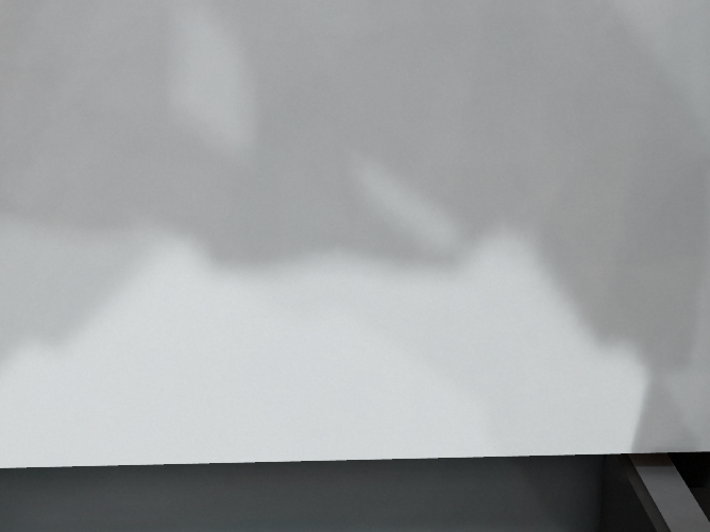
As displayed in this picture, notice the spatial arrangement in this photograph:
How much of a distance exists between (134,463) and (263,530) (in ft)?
0.084

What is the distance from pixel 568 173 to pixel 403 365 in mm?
30

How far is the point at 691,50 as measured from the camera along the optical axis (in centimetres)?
18.1

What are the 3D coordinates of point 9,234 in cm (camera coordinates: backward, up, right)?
(-18.2, 0.4, -4.0)

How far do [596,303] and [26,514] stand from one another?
0.080 meters

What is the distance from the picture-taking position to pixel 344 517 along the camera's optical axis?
21.0 centimetres

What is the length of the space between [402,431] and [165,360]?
3.0 cm

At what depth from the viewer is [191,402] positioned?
0.190 metres

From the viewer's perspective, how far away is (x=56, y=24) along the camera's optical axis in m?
0.176

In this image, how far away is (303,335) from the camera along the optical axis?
0.188 metres

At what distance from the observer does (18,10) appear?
17.5cm

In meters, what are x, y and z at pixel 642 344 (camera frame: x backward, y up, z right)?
(-0.191, -0.009, 0.034)

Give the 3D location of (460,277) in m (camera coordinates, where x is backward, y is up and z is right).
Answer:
(-0.187, -0.001, 0.012)

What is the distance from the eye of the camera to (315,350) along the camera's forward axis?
0.189 meters

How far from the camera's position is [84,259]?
0.184 metres

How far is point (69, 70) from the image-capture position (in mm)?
177
